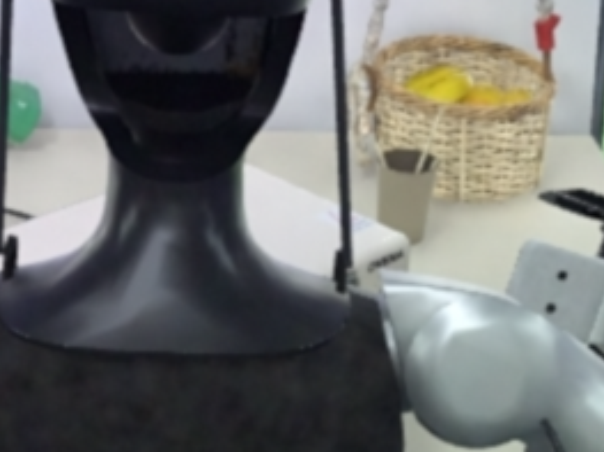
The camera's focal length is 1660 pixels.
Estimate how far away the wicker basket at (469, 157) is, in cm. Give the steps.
Real size ≈ 17.0 cm
Opposite edges: (363, 48), (550, 60)
Size in the image = √((550 − 363)² + (60 − 48)²) = 187 px
Distance from the camera = focal length × real size / size in the image = 1660 × 17.0 / 187 = 150.9 cm
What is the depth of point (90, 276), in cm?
68.9
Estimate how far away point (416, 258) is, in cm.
142.6
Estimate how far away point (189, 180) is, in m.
0.686
